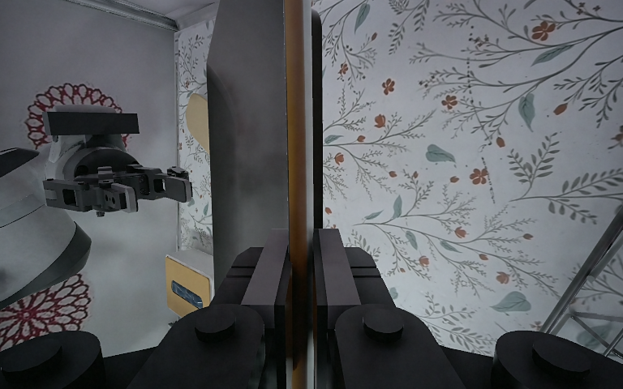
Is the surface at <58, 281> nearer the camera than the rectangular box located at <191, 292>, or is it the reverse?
surface at <58, 281>

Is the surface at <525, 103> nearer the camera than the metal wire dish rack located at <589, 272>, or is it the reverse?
metal wire dish rack located at <589, 272>

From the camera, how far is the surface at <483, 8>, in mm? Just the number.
302

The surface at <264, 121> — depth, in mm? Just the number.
135

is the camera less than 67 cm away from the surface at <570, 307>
yes

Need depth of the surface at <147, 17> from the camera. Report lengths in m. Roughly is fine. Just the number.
0.67

